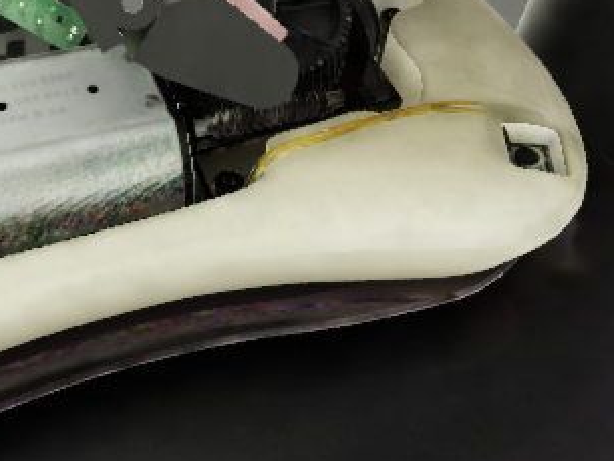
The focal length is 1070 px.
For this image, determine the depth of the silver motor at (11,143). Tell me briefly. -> I'd estimate 250 millimetres.
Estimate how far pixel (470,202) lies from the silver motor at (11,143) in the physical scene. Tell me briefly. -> My estimate is 115 millimetres.
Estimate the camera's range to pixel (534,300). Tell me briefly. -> Approximately 324 millimetres.
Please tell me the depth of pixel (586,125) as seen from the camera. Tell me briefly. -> Looks like 739 millimetres.
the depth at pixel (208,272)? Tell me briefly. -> Maybe 270 millimetres.
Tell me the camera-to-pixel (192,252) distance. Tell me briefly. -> The depth is 263 millimetres.
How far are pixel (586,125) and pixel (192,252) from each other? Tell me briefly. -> Straight line: 530 millimetres.
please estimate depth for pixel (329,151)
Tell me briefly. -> Looks like 277 millimetres.
